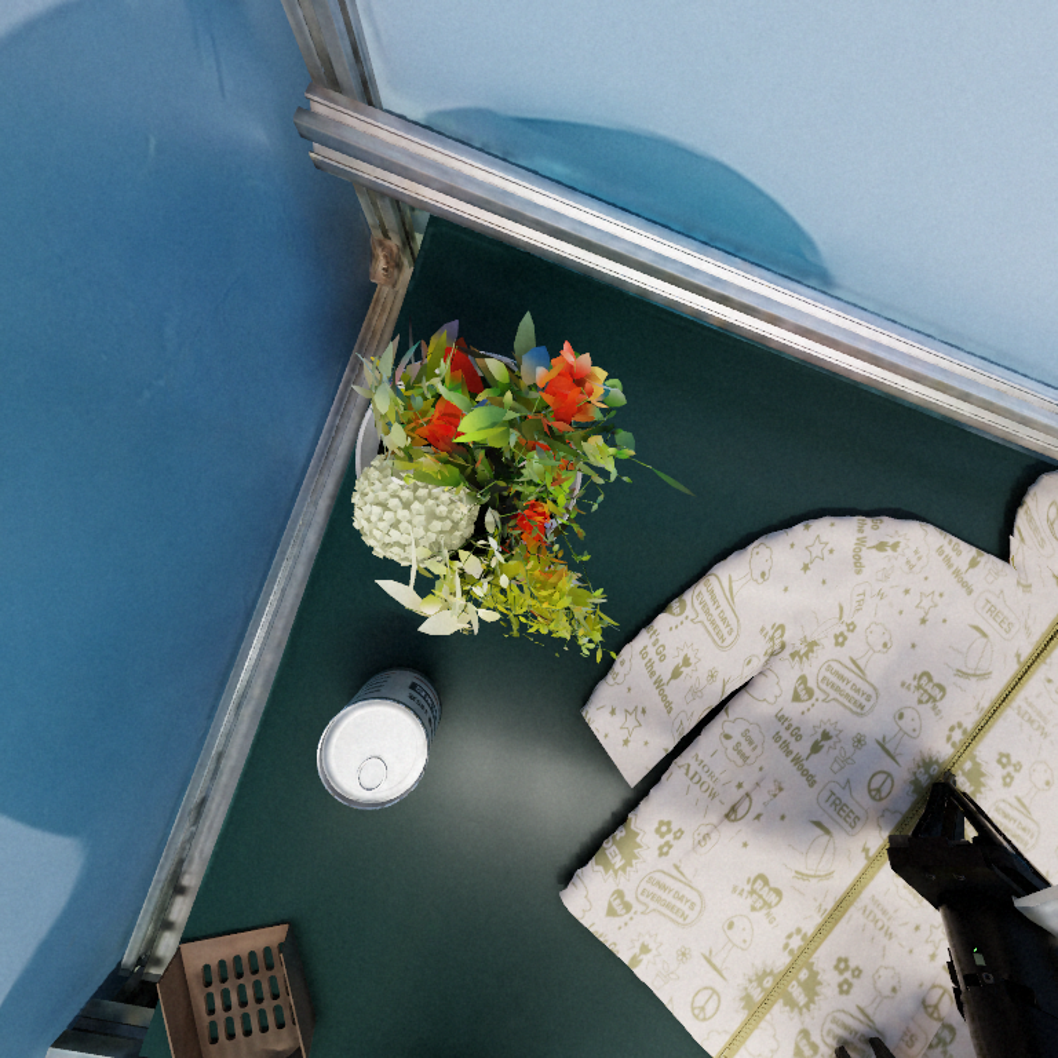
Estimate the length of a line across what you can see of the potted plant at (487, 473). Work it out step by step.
Physical size ~ 11.0 cm
Opposite edges: (472, 629), (499, 355)
Size in pixels = sqrt((499 - 472)**2 + (629 - 355)**2) = 275 px
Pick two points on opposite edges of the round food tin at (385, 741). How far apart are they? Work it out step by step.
Physical size ~ 7.3 cm
Opposite edges: (347, 705), (422, 776)
Size in pixels = sqrt((422 - 347)**2 + (776 - 705)**2) = 103 px
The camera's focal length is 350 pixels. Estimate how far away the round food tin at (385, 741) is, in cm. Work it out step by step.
Distance from the camera = focal length * physical size / size in pixels = 350 * 7.3 / 103 = 24.8 cm
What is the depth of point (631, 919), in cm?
29.7
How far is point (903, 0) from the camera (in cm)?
14.7
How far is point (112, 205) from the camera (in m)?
0.154
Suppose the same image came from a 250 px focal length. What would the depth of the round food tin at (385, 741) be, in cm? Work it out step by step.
Distance from the camera = focal length * physical size / size in pixels = 250 * 7.3 / 103 = 17.7 cm
